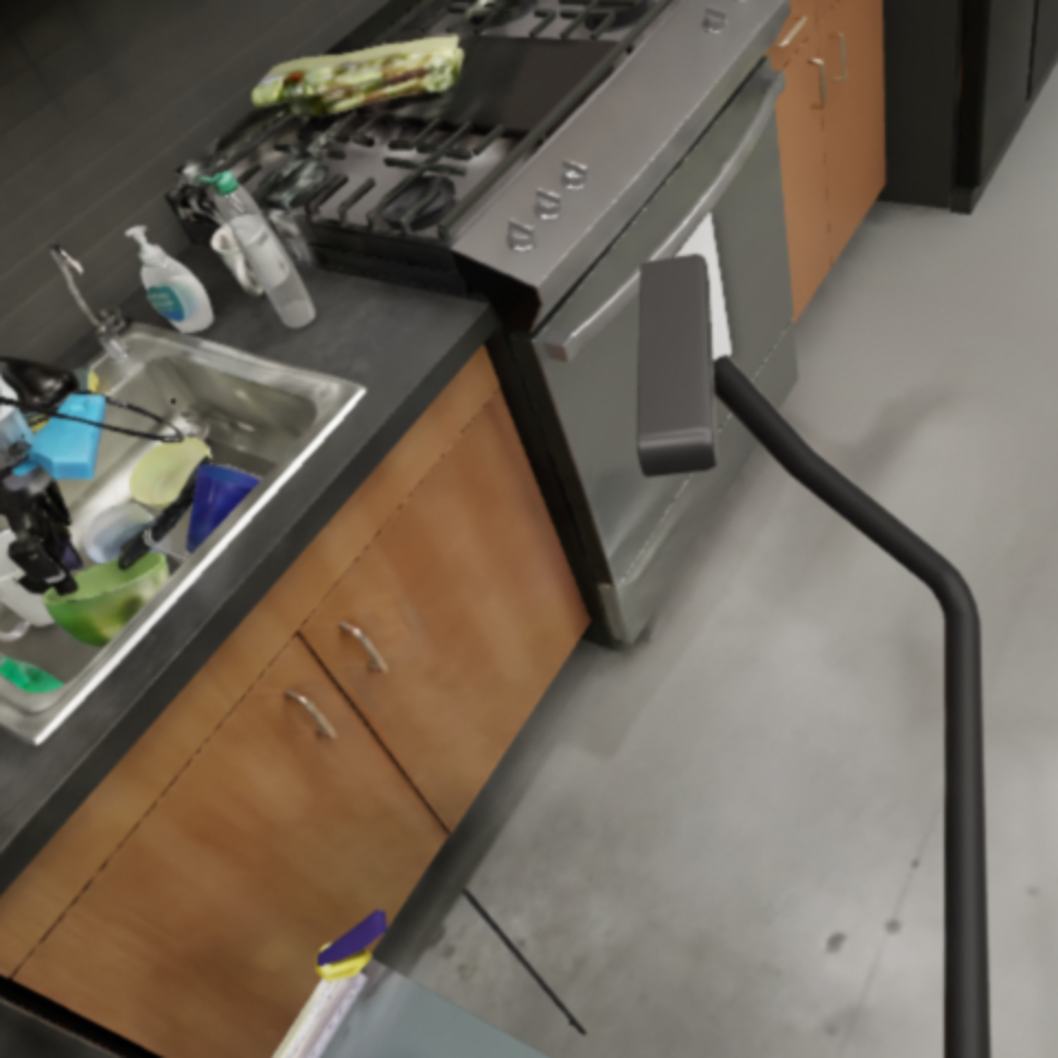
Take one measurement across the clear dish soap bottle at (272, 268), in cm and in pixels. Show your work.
Physical size ≈ 22.5 cm
Edges: (214, 176), (307, 324)
Size in pixels = √((307 - 214)² + (324 - 176)²) = 175 px
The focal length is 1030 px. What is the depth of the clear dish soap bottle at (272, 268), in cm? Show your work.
Depth = focal length × physical size / size in pixels = 1030 × 22.5 / 175 = 132.4 cm
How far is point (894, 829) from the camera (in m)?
1.650
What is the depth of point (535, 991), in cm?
161.5
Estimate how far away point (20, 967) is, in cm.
105.4
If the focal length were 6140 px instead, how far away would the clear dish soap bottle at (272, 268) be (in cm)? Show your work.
Depth = focal length × physical size / size in pixels = 6140 × 22.5 / 175 = 789.4 cm
